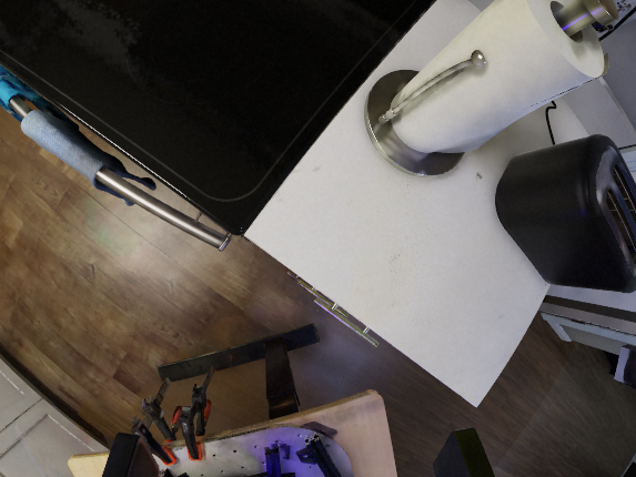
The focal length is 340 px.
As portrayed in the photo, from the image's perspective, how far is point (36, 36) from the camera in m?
0.36

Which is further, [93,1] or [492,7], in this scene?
[93,1]

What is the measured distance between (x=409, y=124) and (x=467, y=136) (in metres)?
0.08

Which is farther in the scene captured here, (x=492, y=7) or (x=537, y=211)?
(x=537, y=211)

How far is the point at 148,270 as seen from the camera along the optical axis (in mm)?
1237

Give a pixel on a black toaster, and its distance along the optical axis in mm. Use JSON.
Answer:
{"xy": [577, 241], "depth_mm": 366}

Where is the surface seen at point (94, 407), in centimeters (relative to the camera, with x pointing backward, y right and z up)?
(-116.0, -102.0, -76.8)

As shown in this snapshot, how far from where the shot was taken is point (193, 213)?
1.28m

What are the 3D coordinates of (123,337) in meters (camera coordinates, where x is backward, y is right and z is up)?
(-1.206, -0.818, -0.410)

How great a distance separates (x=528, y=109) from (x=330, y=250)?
297 millimetres

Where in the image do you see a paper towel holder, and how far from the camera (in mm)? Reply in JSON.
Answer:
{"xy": [386, 141], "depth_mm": 445}

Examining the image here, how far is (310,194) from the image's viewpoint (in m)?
0.44

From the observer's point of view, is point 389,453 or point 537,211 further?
point 389,453

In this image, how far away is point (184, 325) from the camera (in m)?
1.26

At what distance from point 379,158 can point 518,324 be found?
0.37 m

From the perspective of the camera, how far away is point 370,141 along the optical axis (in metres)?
0.46

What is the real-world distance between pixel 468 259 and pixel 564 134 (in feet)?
1.23

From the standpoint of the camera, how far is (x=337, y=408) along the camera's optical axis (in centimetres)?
54.4

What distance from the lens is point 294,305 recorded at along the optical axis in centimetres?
134.7
